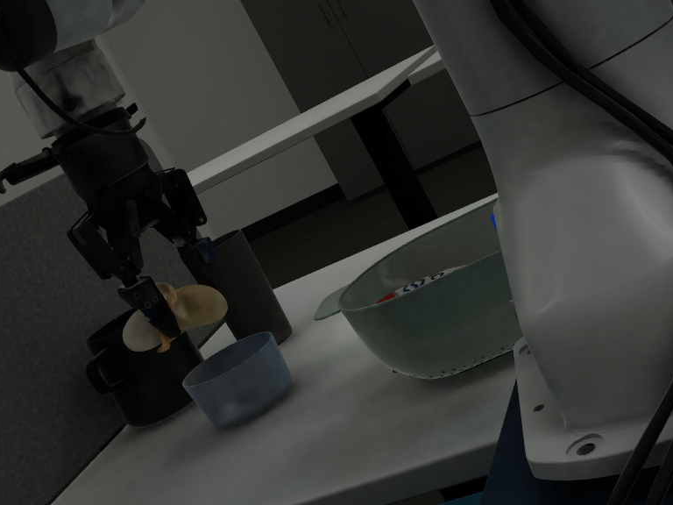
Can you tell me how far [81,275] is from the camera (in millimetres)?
1335

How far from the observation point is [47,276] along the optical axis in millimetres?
1278

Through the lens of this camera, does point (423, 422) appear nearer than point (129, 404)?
Yes

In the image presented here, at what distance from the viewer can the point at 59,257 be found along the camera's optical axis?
1.311m

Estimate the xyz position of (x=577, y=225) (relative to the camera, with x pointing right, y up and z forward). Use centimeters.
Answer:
(10.5, 1.2, 43.6)

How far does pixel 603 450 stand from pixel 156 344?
630 millimetres

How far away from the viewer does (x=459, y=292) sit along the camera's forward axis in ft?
2.637

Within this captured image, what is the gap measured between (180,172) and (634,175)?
2.017 ft

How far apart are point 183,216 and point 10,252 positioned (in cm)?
35.2

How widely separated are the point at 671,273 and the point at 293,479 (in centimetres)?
50.6

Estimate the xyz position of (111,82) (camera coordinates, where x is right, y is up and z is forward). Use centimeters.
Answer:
(-20.4, 15.4, 90.9)

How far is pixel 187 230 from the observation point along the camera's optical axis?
968 millimetres

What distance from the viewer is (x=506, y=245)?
1.571ft

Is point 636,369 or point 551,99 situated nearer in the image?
point 636,369

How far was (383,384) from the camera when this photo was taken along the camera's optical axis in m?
0.947

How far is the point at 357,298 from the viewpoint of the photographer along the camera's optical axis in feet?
3.077

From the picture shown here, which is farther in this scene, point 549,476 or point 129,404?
point 129,404
